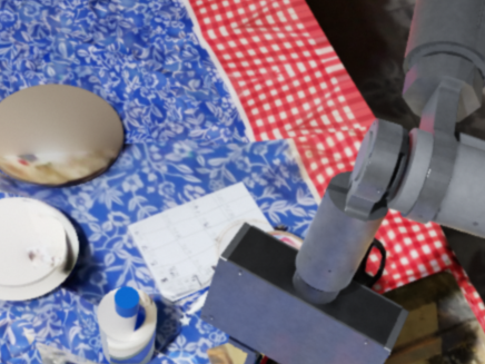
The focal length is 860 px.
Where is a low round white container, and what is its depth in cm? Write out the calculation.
Pixel: (1, 257)
Opposite edges: (15, 197), (15, 300)
Apparent size = 300 - 197 = 103 px
Actual size ~ 12.1 cm
Distance from the camera = focal length * actual size / apparent size = 860 * 12.1 / 103 = 101.0 cm
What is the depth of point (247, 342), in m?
0.689
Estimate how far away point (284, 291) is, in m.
0.632
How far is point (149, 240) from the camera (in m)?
1.022
